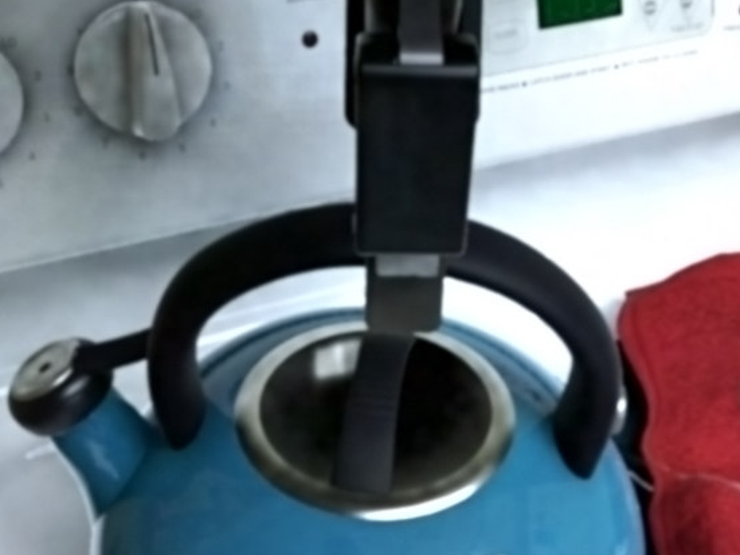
Query: What's the depth to the point at [414, 464]? Use a full sentence.
Result: The point at [414, 464] is at a depth of 16.9in.
Query: is the point at [51, 276] nearer to camera compared to the stove knob located at [132, 78]
True or false?
Result: False
Query: How far does the point at [222, 35] lie from the point of view of this shot? Use a full sentence.
Result: As far as I can tell, the point at [222, 35] is 19.4in from the camera.
